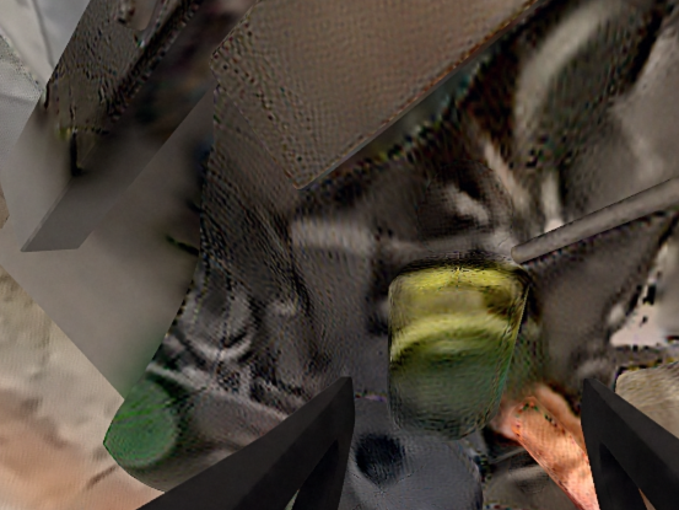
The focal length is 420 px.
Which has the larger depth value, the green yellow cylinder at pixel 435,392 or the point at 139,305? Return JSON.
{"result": "point at 139,305"}
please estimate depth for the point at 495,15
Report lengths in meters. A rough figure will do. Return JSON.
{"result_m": 0.07}
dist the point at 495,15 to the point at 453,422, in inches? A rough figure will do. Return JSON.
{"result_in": 4}
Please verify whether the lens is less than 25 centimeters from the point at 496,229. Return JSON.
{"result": true}
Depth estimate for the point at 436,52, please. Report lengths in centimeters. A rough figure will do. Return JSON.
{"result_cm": 8}
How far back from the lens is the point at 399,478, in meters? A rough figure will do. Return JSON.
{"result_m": 0.16}
